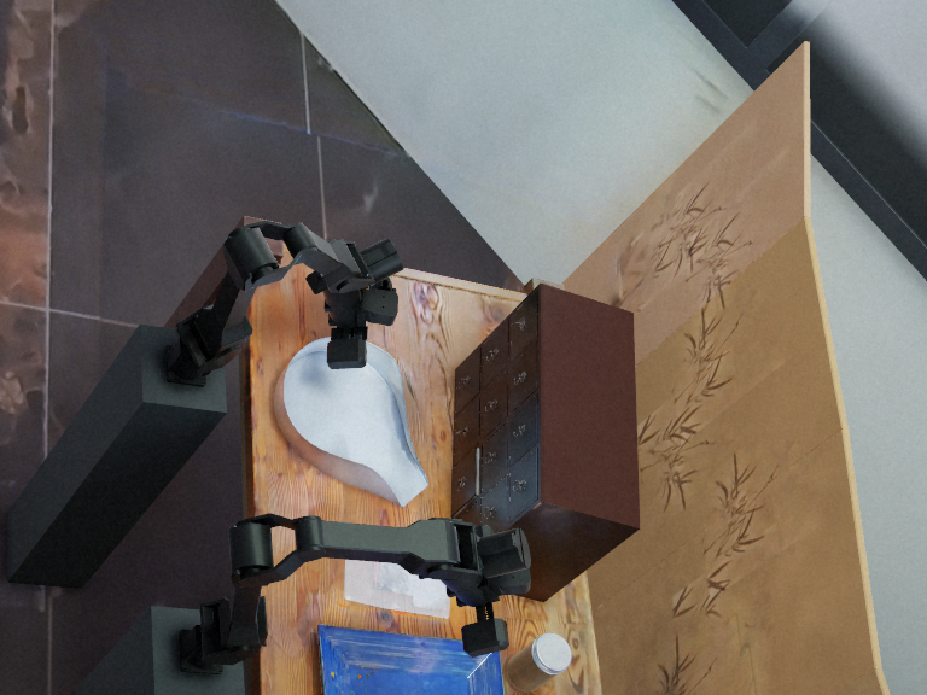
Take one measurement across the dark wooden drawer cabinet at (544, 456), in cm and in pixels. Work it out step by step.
Real size ≈ 51.8 cm
Edge pixels: (544, 283), (544, 602)
Size in the image = 602 - 283 = 319 px
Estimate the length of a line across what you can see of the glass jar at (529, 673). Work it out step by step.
Real size ≈ 6.3 cm
Edge pixels: (516, 654), (539, 687)
Size in the image = √((539 - 516)² + (687 - 654)²) = 40 px
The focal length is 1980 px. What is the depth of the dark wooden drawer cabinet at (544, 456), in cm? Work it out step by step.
Distance from the camera = focal length · real size / size in the image = 1980 · 51.8 / 319 = 321.5 cm
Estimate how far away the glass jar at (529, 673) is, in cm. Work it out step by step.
Distance from the camera = focal length · real size / size in the image = 1980 · 6.3 / 40 = 311.9 cm
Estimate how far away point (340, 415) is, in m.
3.238
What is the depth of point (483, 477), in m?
3.171
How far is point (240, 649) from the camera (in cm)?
280.1
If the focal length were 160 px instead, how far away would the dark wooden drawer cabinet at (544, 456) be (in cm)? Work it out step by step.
Distance from the camera = focal length · real size / size in the image = 160 · 51.8 / 319 = 26.0 cm
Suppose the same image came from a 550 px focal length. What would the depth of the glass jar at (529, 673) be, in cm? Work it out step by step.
Distance from the camera = focal length · real size / size in the image = 550 · 6.3 / 40 = 86.6 cm
